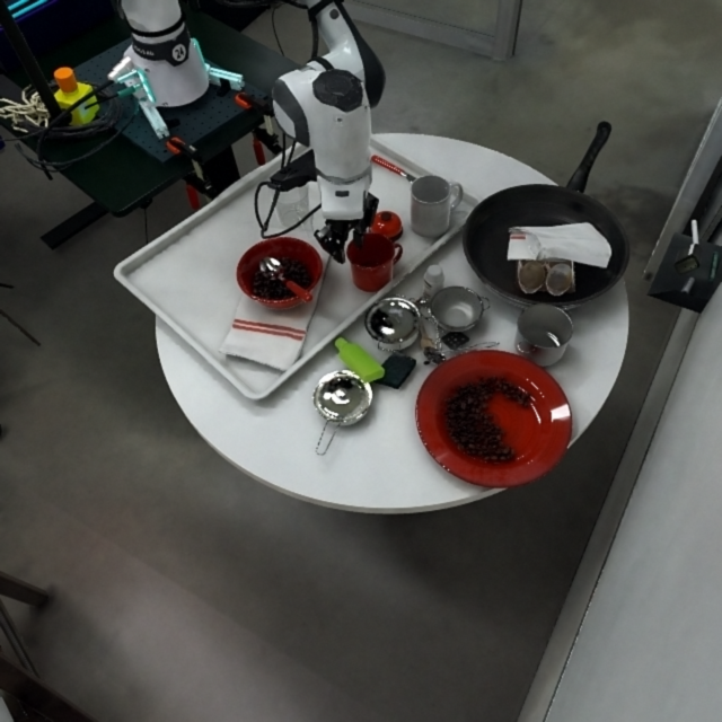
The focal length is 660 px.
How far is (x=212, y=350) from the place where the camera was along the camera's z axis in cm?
121.9

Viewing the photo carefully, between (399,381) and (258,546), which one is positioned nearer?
(399,381)

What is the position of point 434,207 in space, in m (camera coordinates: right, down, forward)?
(0.143, -0.298, 1.272)

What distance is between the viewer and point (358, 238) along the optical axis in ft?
3.898

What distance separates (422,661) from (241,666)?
1.435 feet

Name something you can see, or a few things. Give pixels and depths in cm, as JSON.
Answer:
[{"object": "red plate", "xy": [534, 452], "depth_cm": 107.1}, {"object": "steel cup", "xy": [547, 337], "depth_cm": 120.2}, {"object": "white folded towel", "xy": [553, 246], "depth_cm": 116.2}, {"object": "red mug", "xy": [373, 257], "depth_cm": 130.2}, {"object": "red bowl", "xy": [247, 271], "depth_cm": 127.0}]

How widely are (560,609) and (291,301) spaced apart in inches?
37.90

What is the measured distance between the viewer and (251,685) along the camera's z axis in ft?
5.165

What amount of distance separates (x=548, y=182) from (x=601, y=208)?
167 millimetres

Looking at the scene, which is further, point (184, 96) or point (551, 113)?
point (551, 113)

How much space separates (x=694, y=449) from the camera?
837mm

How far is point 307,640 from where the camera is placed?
5.325ft

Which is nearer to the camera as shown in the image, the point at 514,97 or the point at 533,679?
the point at 533,679

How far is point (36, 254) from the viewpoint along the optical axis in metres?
2.381

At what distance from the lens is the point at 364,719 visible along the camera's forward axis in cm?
152.3

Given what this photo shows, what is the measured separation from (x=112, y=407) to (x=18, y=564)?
49.9 centimetres

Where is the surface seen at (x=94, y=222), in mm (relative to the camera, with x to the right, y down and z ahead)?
(-995, -515, 2455)

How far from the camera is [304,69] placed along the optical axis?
0.973 meters
